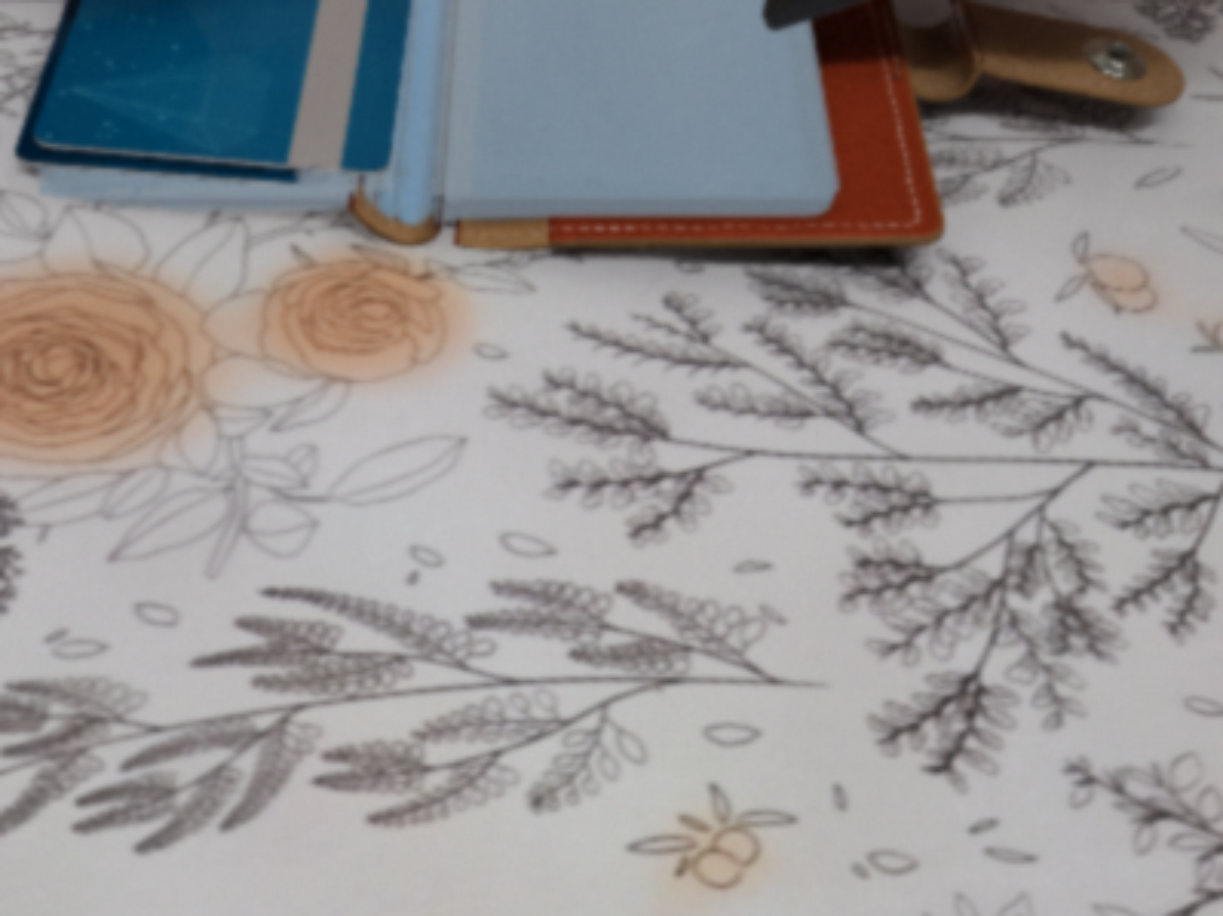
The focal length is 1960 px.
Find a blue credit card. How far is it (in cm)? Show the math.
Position in the image: (255, 75)
Edges: (79, 6), (407, 35)
Span in pixels = √((407 − 79)² + (35 − 6)²) = 329 px
Physical span ≈ 5.4 cm
Distance = focal length × physical span ÷ span in pixels = 1960 × 5.4 ÷ 329 = 32.2 cm
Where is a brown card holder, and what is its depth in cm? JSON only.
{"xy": [562, 59], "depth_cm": 31.9}
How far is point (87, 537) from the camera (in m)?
0.245
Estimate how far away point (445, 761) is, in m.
0.225
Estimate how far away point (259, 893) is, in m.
0.210
